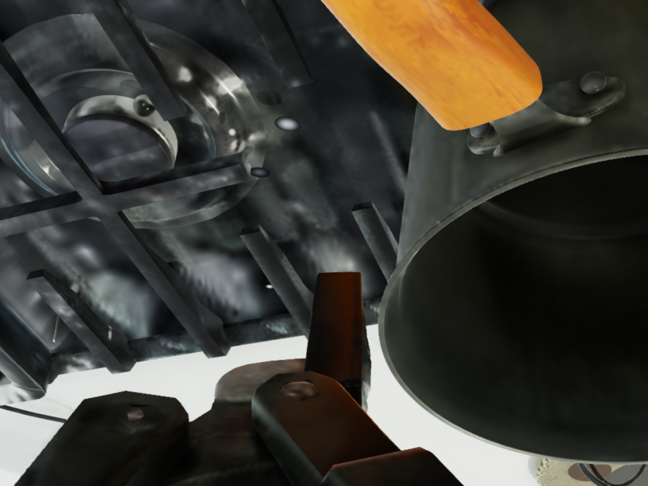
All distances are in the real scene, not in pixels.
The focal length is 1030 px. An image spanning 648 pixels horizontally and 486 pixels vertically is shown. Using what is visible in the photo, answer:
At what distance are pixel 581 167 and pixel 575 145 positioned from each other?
0.145m

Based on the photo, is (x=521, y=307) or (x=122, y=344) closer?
(x=521, y=307)

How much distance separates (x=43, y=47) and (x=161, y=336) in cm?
18.8

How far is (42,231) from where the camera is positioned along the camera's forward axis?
0.576m

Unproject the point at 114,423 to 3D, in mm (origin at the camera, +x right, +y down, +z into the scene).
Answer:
(-24, 20, 116)

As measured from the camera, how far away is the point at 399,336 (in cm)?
36.4

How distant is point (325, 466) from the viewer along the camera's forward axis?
106 millimetres

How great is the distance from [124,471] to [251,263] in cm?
47.0

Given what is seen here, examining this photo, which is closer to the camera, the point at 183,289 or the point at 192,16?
the point at 192,16

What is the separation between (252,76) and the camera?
18.89 inches

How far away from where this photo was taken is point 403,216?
1.185 ft

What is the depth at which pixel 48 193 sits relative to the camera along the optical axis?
0.551 m

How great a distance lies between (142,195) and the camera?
0.473 metres

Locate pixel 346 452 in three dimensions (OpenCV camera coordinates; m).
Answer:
(0.002, 0.022, 0.109)

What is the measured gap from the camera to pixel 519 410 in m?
0.406

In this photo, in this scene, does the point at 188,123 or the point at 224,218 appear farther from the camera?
the point at 224,218

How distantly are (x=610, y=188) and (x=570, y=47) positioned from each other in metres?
0.130
